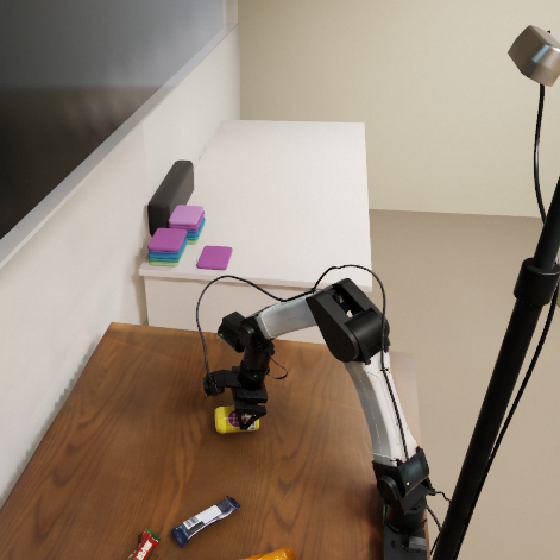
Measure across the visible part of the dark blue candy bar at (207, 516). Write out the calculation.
Real size ≈ 14.3 cm
Opposite edges: (175, 539), (234, 499)
Size in the image = √((234 - 175)² + (539 - 499)²) = 71 px
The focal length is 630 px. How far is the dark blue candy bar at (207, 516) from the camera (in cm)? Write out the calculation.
Depth = focal length · real size / size in the image = 630 · 14.3 / 71 = 126.9 cm
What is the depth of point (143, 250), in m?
2.25
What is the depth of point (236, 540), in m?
1.18
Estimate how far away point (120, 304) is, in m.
2.06
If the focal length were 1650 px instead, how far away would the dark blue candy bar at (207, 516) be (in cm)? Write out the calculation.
Depth = focal length · real size / size in the image = 1650 · 14.3 / 71 = 332.3 cm
